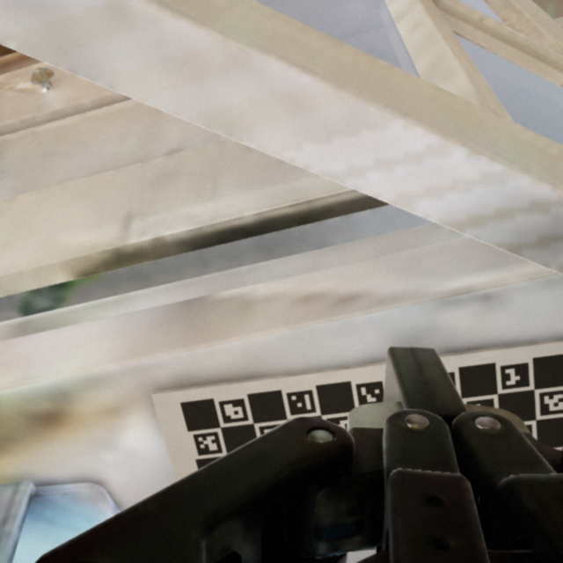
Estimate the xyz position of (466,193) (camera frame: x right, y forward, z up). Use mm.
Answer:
(57, 206, 27)

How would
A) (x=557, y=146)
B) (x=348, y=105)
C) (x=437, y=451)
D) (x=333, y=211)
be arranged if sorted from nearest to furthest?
1. (x=437, y=451)
2. (x=348, y=105)
3. (x=557, y=146)
4. (x=333, y=211)

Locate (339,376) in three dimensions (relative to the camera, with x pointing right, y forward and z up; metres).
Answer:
(0.034, 0.386, -0.055)

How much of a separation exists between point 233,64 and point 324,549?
127mm

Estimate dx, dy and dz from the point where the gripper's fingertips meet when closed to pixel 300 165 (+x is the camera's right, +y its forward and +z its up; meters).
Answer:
(-0.026, 0.033, 0.060)

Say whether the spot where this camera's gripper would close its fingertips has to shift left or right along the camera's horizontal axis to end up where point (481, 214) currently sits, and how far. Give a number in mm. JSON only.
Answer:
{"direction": "right", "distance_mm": 32}

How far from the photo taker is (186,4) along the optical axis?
0.18 meters

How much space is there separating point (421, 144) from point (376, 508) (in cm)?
11.6

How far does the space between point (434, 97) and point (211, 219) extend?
0.891 feet

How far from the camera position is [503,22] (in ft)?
1.82

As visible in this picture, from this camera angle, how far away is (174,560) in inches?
3.35

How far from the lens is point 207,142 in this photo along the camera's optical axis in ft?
2.20

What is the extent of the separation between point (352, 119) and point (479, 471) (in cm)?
11.4

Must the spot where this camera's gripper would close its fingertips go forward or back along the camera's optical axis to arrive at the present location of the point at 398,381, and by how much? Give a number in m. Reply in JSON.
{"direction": "back", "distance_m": 0.022}

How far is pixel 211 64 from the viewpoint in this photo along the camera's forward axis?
0.596 feet

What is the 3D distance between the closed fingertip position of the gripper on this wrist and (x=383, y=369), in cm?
21.8

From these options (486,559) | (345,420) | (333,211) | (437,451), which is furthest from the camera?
(333,211)

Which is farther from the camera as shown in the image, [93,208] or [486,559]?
[93,208]

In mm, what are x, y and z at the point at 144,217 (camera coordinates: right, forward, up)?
(-104, 506, 49)

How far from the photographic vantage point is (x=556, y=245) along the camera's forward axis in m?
0.22

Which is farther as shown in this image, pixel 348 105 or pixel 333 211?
pixel 333 211

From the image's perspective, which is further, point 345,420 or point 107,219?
point 107,219

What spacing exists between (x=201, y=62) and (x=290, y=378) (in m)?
0.24

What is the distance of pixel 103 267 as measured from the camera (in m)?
0.49

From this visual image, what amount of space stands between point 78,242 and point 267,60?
1.175 ft

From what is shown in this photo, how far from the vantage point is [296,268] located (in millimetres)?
465

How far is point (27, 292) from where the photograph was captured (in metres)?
0.68
